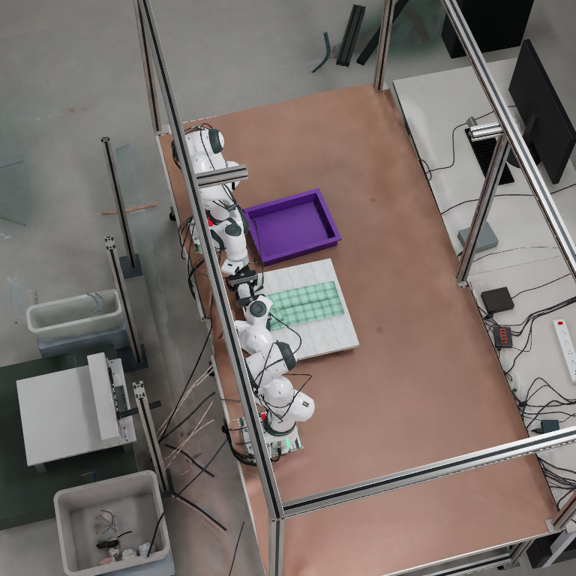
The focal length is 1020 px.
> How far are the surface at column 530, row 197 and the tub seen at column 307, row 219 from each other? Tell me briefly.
Around 1.08 meters, point to point.
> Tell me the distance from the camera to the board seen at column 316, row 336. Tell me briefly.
Around 4.40 meters.
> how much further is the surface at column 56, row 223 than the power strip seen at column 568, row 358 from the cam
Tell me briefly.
My estimate is 1.22 meters.
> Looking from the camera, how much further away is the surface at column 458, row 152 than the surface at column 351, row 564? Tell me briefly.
Depth difference is 1.03 meters.
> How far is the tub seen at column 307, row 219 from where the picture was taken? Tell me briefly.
It's roughly 4.80 meters from the lens.
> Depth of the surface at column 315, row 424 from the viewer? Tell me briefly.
Depth: 4.29 meters.
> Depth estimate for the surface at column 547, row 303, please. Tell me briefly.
Somewhere near 4.61 meters.
